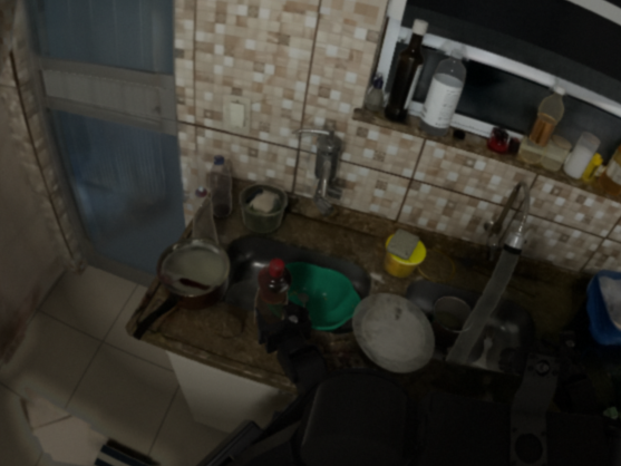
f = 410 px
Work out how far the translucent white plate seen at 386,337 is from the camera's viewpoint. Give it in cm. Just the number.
95.7
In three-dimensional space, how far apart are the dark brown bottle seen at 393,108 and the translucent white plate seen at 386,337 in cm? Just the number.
56.2
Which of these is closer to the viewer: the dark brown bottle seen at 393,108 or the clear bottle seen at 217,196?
dark brown bottle
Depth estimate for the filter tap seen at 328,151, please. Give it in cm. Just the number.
101.9
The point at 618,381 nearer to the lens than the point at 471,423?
No
